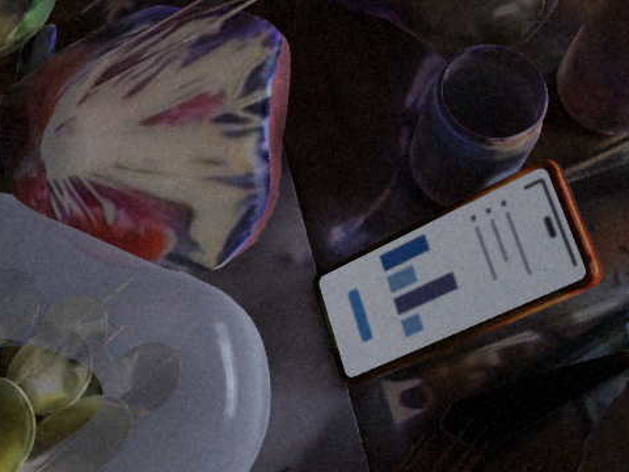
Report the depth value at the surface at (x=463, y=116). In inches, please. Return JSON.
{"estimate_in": 27.6}
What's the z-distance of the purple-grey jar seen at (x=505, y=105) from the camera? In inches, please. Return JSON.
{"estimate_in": 26.2}
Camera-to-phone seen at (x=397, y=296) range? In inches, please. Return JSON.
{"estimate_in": 23.9}
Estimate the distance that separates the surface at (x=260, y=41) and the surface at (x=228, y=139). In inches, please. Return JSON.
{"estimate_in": 2.4}
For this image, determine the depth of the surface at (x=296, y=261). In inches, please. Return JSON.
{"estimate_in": 25.7}
